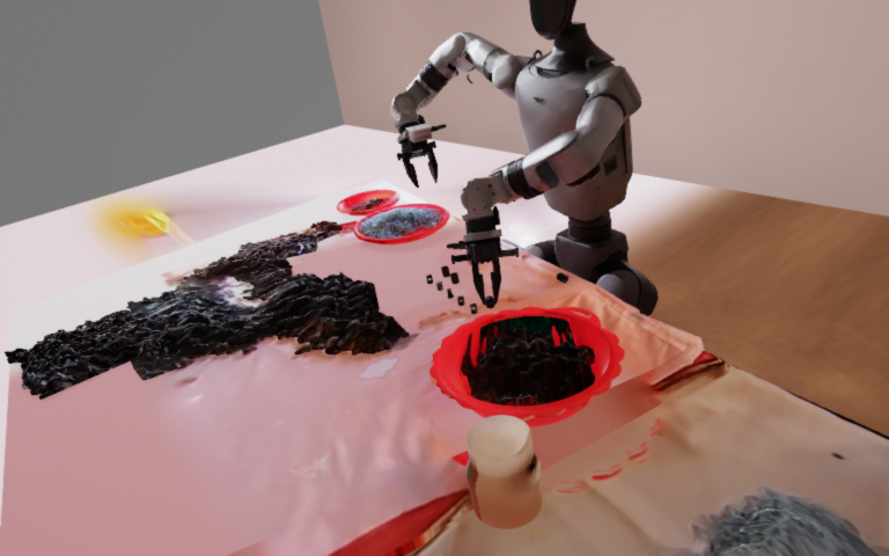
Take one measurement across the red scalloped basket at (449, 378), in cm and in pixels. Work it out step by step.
Actual span: about 24.9 cm
Edge pixels: (432, 367), (621, 367)
Apparent span = 621 - 432 = 189 px
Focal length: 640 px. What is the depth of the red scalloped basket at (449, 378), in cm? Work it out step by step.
Depth = focal length * actual span / apparent span = 640 * 24.9 / 189 = 84.3 cm
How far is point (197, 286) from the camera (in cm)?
139.1
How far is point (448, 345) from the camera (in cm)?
91.7
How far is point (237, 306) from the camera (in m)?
1.28
